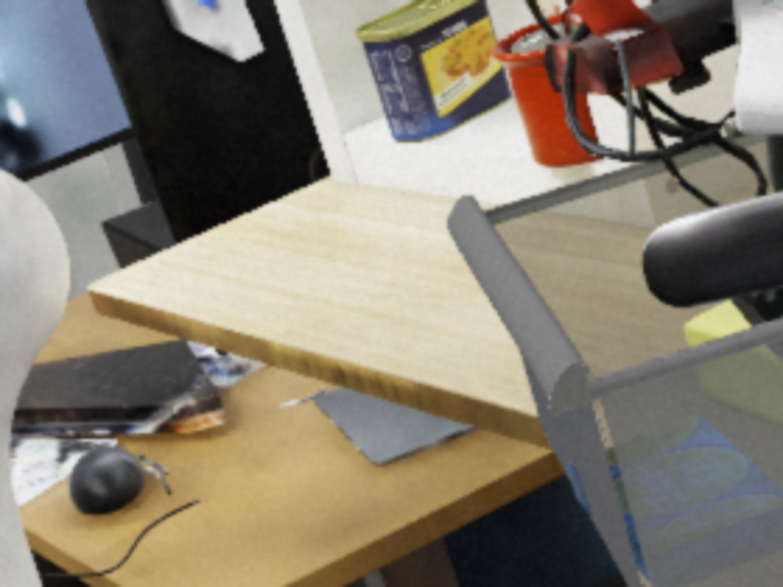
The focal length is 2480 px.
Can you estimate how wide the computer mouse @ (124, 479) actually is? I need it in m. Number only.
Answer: 0.07
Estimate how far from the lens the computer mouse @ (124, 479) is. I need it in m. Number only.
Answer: 2.25
